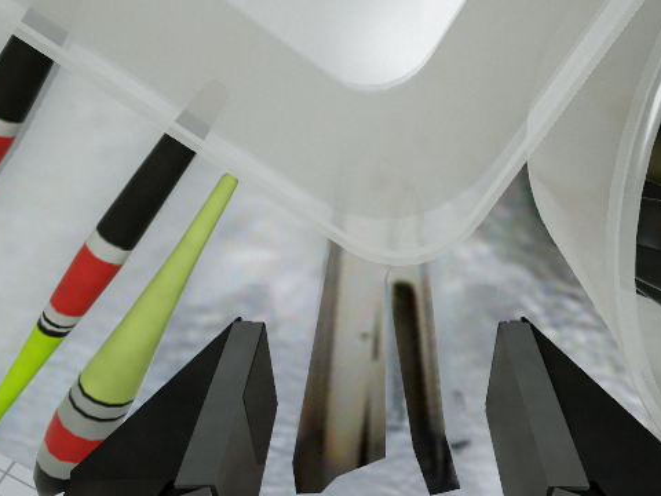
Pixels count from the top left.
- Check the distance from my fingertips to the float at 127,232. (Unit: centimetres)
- 6.4 cm
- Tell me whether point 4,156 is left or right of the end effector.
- Left
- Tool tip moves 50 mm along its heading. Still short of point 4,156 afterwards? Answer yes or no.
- No
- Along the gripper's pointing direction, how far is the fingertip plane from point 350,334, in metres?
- 0.008 m
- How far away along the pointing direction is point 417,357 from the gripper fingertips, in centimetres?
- 0.6 cm
